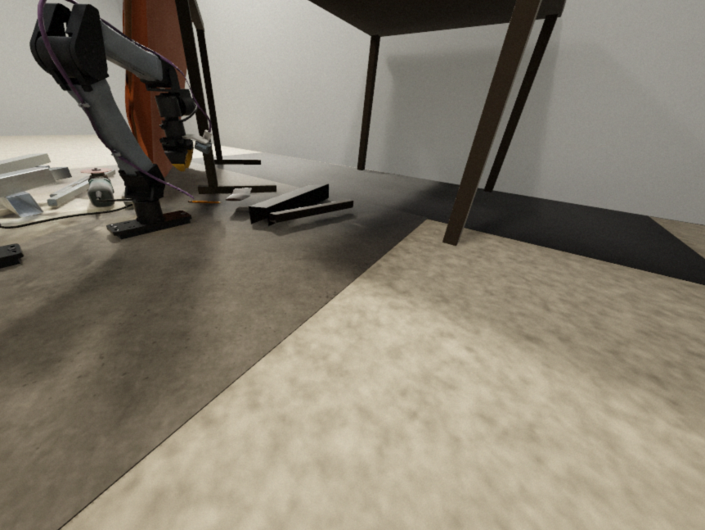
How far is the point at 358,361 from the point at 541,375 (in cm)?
26.4

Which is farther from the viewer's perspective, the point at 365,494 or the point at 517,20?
the point at 517,20

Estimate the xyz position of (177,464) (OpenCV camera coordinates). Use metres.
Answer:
(-0.177, 0.199, 0.232)

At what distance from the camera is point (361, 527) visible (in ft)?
0.717

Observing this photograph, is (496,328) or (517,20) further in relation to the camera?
(517,20)

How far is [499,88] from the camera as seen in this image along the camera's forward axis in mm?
604

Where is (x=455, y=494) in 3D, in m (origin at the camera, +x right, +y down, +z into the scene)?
(0.095, 0.221, 0.253)

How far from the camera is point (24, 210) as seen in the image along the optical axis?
686 millimetres

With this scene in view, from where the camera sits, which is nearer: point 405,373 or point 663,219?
point 405,373

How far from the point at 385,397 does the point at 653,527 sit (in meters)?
0.251

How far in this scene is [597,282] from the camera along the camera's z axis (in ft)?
2.213

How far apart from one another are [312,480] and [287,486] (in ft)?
0.080

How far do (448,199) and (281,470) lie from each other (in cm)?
124.3

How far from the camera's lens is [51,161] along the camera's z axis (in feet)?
4.275

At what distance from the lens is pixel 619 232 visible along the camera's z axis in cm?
103.7

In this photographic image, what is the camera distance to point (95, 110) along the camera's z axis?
1.598ft

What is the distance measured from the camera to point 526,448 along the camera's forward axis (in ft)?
0.990
